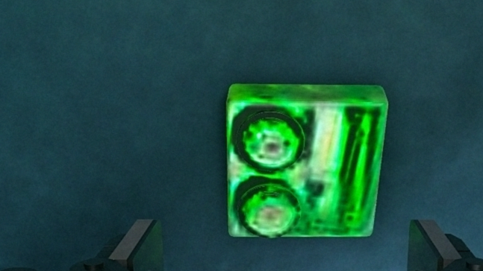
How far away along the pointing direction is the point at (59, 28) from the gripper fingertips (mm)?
About 56mm.
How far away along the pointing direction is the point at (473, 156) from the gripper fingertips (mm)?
About 72mm.
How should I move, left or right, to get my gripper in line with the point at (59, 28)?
Easy: left.
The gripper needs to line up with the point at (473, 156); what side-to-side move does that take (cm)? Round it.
8cm to the right, roughly.
